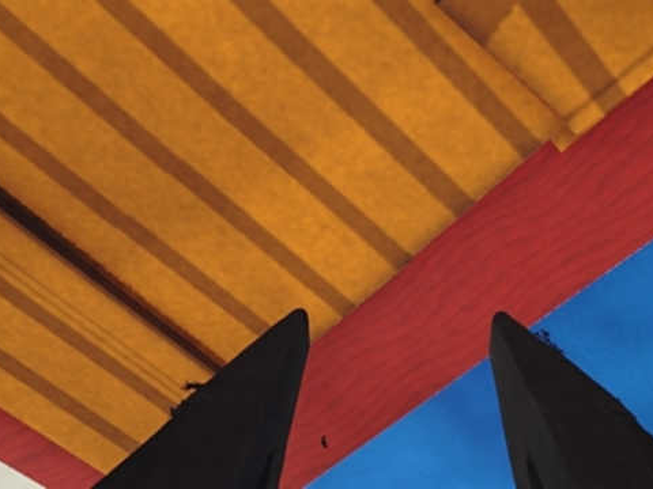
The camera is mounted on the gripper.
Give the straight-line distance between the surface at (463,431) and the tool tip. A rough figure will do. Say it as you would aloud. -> twenty-three centimetres
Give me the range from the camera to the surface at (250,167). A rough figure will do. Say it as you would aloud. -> eighteen centimetres
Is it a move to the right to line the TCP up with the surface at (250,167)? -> nope
